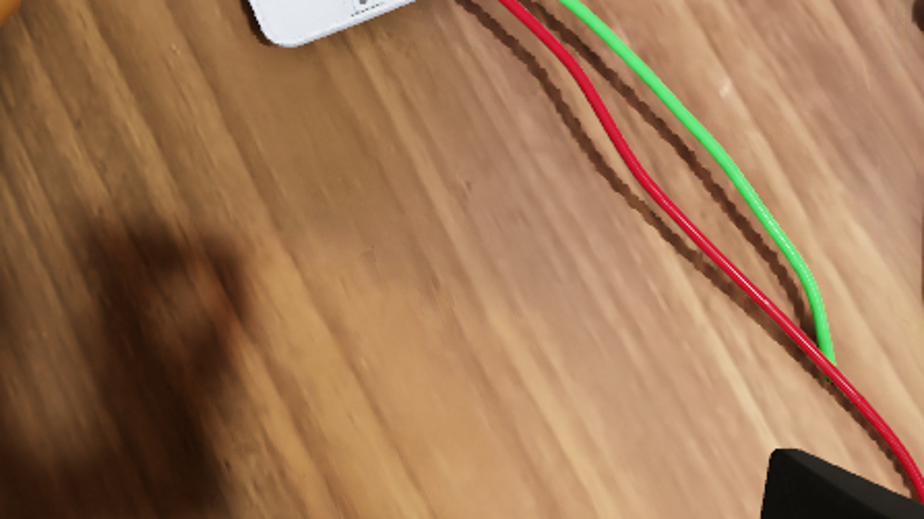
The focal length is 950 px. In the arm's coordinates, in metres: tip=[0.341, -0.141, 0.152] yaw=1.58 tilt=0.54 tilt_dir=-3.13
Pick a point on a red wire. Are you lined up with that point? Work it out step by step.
Red wire: at (736, 276)
Going straight down, the gripper lands at: (360, 410)
Gap right in the picture: about 0.102 m
Gap up in the picture: about 0.037 m
Picture right, in the arm's axes = (cos(yaw), sin(yaw)) = (cos(1.58), sin(1.58)) = (-0.009, 1.000)
Picture up, in the arm's axes = (-sin(yaw), cos(yaw)) = (-1.000, -0.009)
Move = gap right * picture right + gap up * picture up = 0.102 * (-0.009, 1.000) + 0.037 * (-1.000, -0.009) = (-0.038, 0.102) m
New position = tip + move = (0.341, -0.141) + (-0.038, 0.102) = (0.303, -0.039) m
Length of the move = sqrt((-0.038)^2 + 0.102^2) = 0.109 m
Lined up (within 0.02 m)? 0.109 >= 0.02, so no
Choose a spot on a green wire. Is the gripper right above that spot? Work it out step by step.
Green wire: at (776, 232)
Going straight down, the gripper lands at: (360, 410)
Gap right in the picture: about 0.113 m
Gap up in the picture: about 0.048 m
Picture right, in the arm's axes = (cos(yaw), sin(yaw)) = (cos(1.58), sin(1.58)) = (-0.009, 1.000)
Picture up, in the arm's axes = (-sin(yaw), cos(yaw)) = (-1.000, -0.009)
Move = gap right * picture right + gap up * picture up = 0.113 * (-0.009, 1.000) + 0.048 * (-1.000, -0.009) = (-0.049, 0.113) m
New position = tip + move = (0.341, -0.141) + (-0.049, 0.113) = (0.292, -0.028) m
Length of the move = sqrt((-0.049)^2 + 0.113^2) = 0.123 m
Lined up (within 0.02 m)? 0.123 >= 0.02, so no
